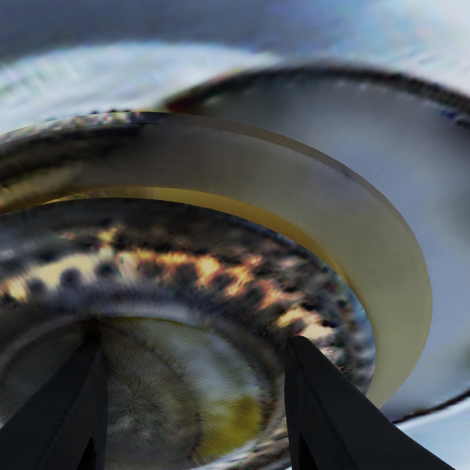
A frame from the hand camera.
The up/down offset of the spot at pixel 178,438 from the tool axis, in the gripper frame, is 24 mm down.
The off-center distance of the spot at pixel 178,438 from the gripper centerline is 3 mm left.
Taken left-right from the claw, the spot at pixel 453,256 is located 42 mm right.
For a straight-on approach to the spot at pixel 201,462, shift the end effector 1 mm right and 31 mm down.
Relative to the camera, the spot at pixel 178,438 sits at a depth of 128 mm.
